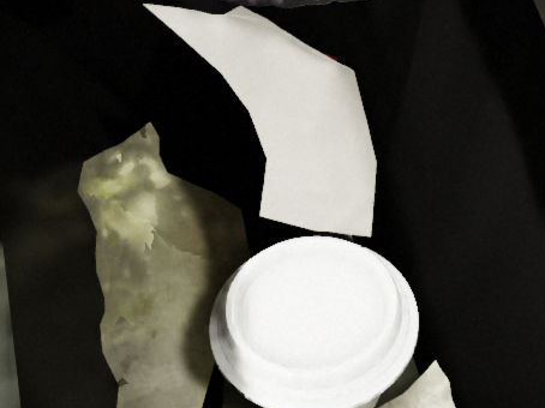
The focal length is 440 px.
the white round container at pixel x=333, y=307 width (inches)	3.4
